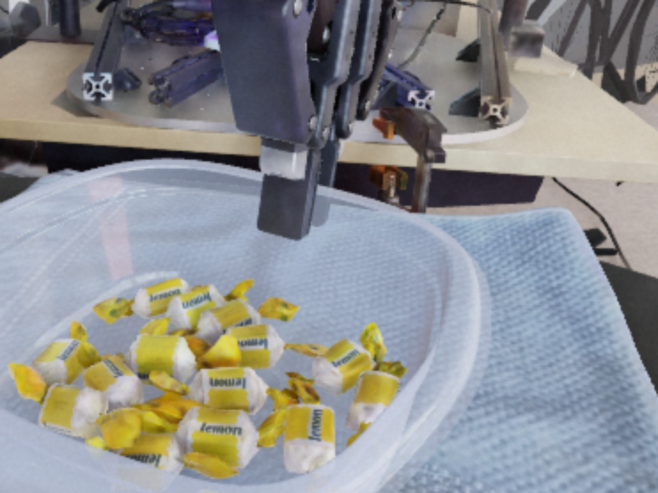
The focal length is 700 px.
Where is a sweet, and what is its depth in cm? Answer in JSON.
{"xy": [78, 408], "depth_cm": 22.2}
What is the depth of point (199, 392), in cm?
23.8
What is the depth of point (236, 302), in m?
0.28
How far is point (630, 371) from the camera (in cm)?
29.3
